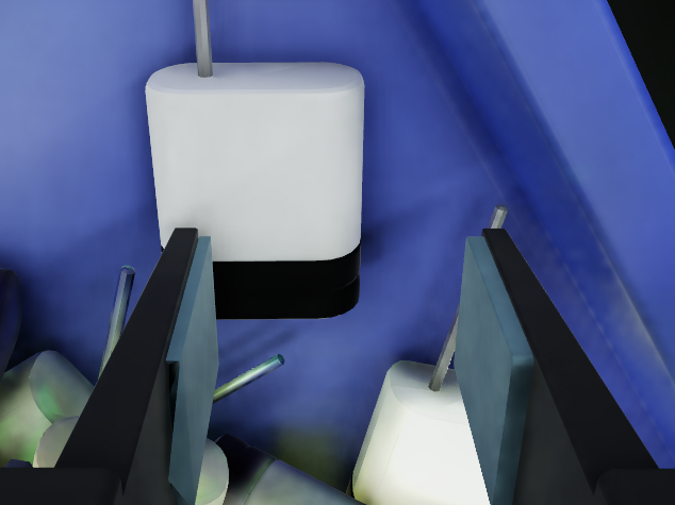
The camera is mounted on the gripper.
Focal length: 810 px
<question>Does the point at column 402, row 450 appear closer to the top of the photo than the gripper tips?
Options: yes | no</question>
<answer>no</answer>
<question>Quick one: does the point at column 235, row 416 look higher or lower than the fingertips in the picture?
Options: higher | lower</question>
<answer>lower</answer>
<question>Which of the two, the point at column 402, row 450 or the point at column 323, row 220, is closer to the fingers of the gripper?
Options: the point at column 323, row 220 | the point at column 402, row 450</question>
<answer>the point at column 323, row 220</answer>
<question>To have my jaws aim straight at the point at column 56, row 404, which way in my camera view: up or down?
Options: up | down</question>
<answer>down</answer>
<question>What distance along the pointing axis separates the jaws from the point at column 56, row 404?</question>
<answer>1.0 cm</answer>
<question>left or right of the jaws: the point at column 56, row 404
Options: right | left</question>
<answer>left</answer>
